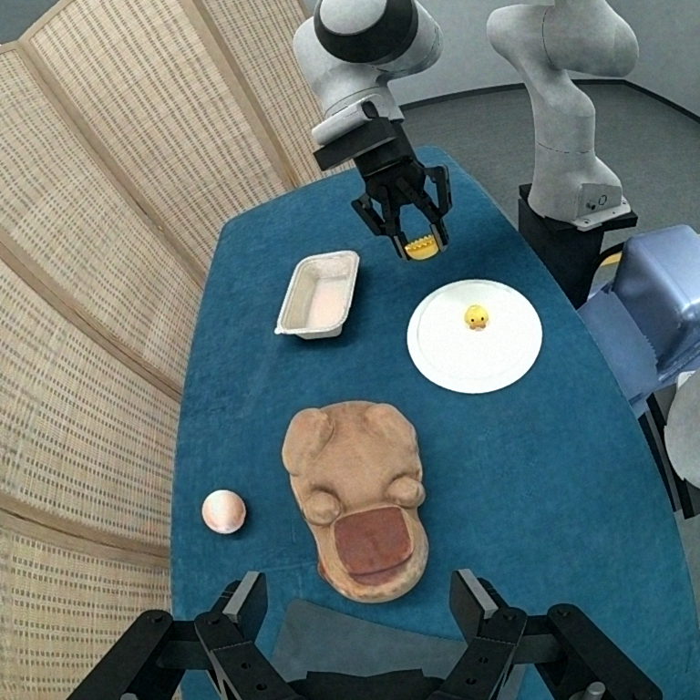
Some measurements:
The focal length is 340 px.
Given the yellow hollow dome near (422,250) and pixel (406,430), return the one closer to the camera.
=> pixel (406,430)
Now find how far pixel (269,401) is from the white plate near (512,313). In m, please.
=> 0.394
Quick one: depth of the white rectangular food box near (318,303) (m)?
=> 0.615
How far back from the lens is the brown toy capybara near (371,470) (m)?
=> 0.301
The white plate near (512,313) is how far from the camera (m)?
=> 0.452
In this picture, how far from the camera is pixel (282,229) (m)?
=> 0.824
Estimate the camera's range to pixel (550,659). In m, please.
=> 0.065
